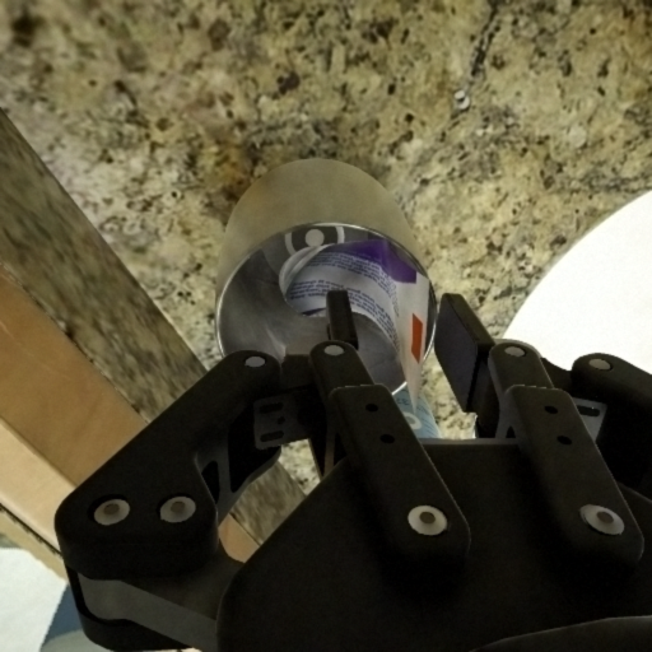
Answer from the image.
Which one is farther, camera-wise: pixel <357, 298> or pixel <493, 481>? pixel <357, 298>
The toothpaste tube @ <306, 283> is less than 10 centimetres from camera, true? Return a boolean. false
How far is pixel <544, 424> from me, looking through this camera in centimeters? 9.4 centimetres
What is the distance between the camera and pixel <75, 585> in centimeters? 8.3 centimetres
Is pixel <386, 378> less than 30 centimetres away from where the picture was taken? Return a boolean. true
